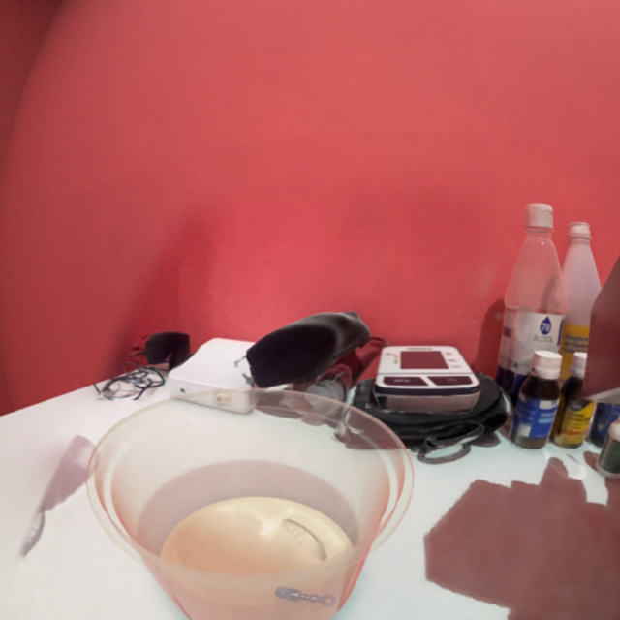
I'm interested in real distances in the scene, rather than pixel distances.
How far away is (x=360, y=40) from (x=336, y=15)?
0.254 ft

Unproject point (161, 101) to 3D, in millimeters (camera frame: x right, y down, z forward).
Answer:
(-291, -409, 465)

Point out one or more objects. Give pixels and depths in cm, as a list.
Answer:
- brown bottle (535,419): 20.1 cm
- large clear plastic bowl (170,473): 13.4 cm
- white blood pressure monitor (419,381): 24.6 cm

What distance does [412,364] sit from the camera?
0.953 feet

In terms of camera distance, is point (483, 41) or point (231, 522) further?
point (483, 41)

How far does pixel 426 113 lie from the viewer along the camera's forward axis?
1.076ft

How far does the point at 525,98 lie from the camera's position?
0.276 metres

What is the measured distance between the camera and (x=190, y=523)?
134 mm

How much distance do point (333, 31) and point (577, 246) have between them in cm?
45.5

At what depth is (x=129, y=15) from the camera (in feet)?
1.613

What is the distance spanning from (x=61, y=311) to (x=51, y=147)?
0.523m

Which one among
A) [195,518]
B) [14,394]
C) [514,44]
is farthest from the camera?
[14,394]

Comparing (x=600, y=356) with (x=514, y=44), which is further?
(x=514, y=44)

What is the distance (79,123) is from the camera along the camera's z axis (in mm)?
569

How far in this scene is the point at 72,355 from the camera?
645 millimetres

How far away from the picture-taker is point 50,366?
71.2 centimetres

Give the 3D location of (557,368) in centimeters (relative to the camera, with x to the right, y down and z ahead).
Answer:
(20.5, 4.9, 19.7)

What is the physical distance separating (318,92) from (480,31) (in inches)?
10.77
